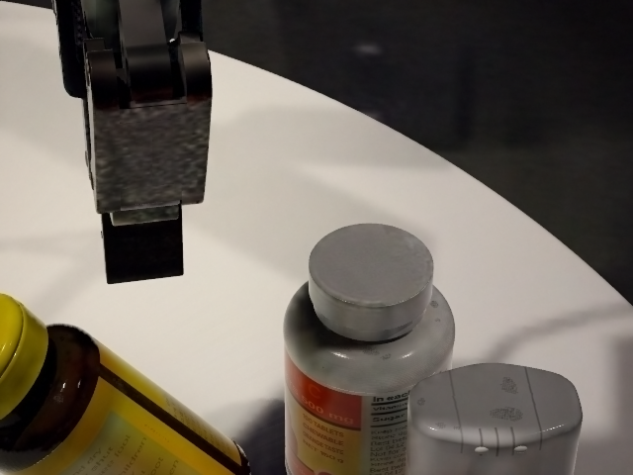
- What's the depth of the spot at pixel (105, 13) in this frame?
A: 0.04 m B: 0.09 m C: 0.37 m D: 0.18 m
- C
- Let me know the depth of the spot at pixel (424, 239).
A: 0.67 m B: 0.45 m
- A
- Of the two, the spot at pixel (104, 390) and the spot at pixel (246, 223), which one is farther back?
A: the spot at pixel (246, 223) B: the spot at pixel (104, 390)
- A
